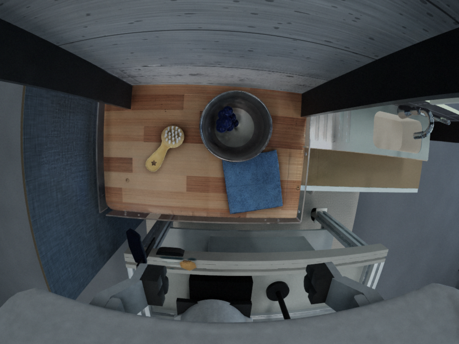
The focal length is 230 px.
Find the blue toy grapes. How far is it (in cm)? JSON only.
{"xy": [229, 118], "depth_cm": 36.8}
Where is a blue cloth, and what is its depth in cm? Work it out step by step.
Pixel: (259, 191)
Edge pixels: (225, 186), (280, 177)
Apparent span = sqrt((280 - 225)**2 + (186 - 177)**2) = 56 px
True span ~ 10.2 cm
Distance = focal length * true span / apparent span = 230 * 10.2 / 56 = 41.9 cm
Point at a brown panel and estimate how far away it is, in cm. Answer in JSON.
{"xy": [311, 189], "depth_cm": 50.7}
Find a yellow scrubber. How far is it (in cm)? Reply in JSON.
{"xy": [175, 138], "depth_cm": 38.6}
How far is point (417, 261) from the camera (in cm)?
108.6
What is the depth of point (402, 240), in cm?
104.5
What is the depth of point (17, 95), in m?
0.821
